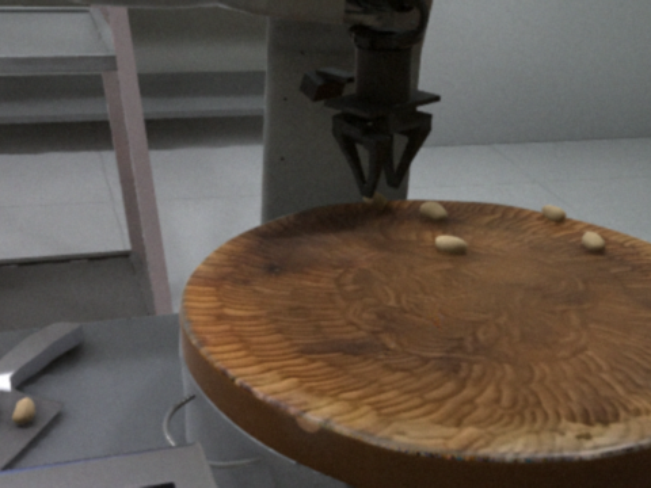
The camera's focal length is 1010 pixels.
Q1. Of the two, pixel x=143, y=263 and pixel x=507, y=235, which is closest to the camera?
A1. From the camera's viewpoint, the closer of pixel x=143, y=263 and pixel x=507, y=235 is pixel x=507, y=235.

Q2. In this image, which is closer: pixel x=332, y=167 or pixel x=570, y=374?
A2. Out of pixel x=332, y=167 and pixel x=570, y=374, closest to the camera is pixel x=570, y=374.

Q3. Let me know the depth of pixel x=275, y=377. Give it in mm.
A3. The distance from the camera to pixel x=275, y=377 is 722 mm.

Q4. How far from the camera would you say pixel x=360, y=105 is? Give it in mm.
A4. The z-distance from the camera to pixel x=360, y=105 is 994 mm.

